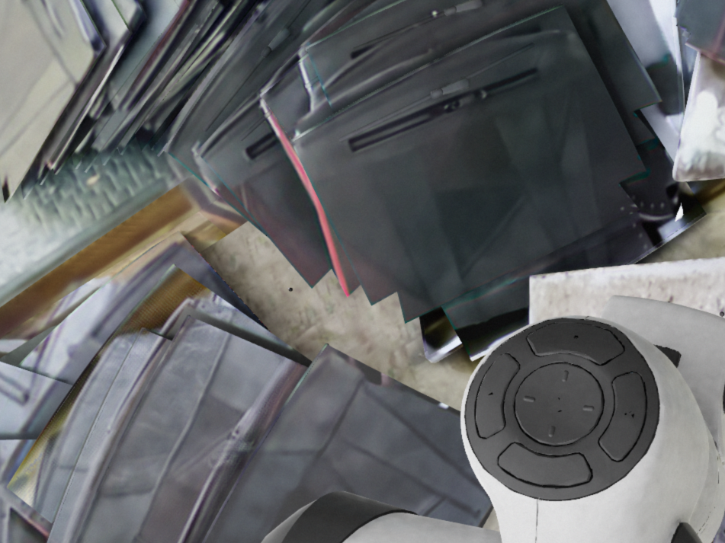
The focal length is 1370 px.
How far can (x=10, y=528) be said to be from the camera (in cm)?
97.7

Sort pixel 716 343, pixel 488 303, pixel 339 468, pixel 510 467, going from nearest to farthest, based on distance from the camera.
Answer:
pixel 510 467 → pixel 716 343 → pixel 339 468 → pixel 488 303

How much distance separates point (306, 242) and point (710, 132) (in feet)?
0.960

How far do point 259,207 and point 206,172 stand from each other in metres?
0.048

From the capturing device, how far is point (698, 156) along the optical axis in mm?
936

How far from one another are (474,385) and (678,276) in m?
0.452

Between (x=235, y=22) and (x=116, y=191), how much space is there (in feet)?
0.505

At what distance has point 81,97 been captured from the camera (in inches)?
39.51

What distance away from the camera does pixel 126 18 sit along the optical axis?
0.990 m

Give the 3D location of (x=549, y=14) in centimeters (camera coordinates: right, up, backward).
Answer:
(12.6, 17.3, -92.9)

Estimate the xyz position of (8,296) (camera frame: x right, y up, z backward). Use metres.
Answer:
(-0.264, -0.019, -1.031)

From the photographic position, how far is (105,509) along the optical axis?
3.084 ft

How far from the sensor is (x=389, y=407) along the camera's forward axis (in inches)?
36.06

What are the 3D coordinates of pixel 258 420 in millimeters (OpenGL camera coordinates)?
(-72, -103, -949)

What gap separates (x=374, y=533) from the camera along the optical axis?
53.3 cm

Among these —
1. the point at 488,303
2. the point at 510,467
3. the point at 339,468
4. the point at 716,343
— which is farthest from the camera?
the point at 488,303

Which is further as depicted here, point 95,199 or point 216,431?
point 95,199

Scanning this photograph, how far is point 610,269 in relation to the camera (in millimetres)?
929

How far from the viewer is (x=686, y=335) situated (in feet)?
2.048

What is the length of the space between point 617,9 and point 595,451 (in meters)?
0.619

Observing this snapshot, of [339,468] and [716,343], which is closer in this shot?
[716,343]

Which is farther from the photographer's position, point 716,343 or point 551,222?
point 551,222

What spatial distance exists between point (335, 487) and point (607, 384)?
45.9 cm
